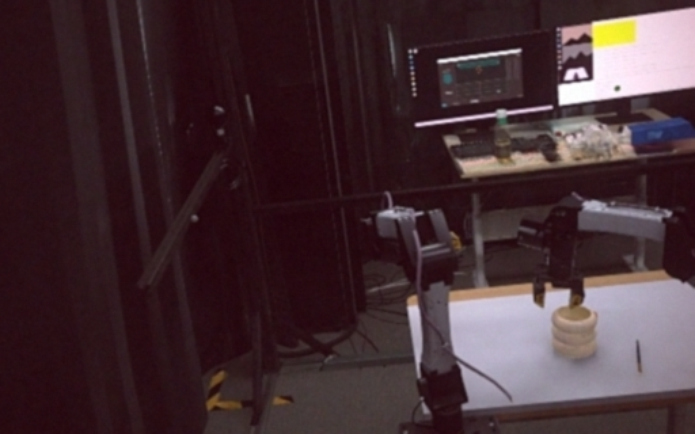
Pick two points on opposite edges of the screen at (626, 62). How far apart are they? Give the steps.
Real span: about 47.1 cm
Endpoints: (621, 16), (633, 123)
Span in the image = sqrt((633 - 621)^2 + (123 - 16)^2) = 108 px
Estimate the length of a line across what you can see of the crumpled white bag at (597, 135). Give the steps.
Real span: about 10.4 cm
Endpoints: (585, 138), (612, 133)
Span in the image = sqrt((612 - 585)^2 + (138 - 133)^2) = 27 px
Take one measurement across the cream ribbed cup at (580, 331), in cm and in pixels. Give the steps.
Real span: about 10.4 cm
Endpoints: (551, 331), (596, 331)
Span in the image = 596 - 551 = 45 px
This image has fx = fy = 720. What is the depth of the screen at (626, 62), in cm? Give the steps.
Depth = focal length * real span / span in the image = 720 * 47.1 / 108 = 314.0 cm
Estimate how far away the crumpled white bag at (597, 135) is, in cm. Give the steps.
Depth = focal length * real span / span in the image = 720 * 10.4 / 27 = 277.3 cm
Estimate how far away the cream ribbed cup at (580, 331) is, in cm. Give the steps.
Depth = focal length * real span / span in the image = 720 * 10.4 / 45 = 166.4 cm
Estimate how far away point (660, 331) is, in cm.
177.7
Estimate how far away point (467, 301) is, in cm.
203.2
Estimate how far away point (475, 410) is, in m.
1.577
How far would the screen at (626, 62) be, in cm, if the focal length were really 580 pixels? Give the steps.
Depth = focal length * real span / span in the image = 580 * 47.1 / 108 = 252.9 cm
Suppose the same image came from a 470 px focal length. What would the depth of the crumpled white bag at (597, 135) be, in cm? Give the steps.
Depth = focal length * real span / span in the image = 470 * 10.4 / 27 = 181.0 cm
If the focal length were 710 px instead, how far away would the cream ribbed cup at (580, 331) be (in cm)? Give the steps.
Depth = focal length * real span / span in the image = 710 * 10.4 / 45 = 164.1 cm
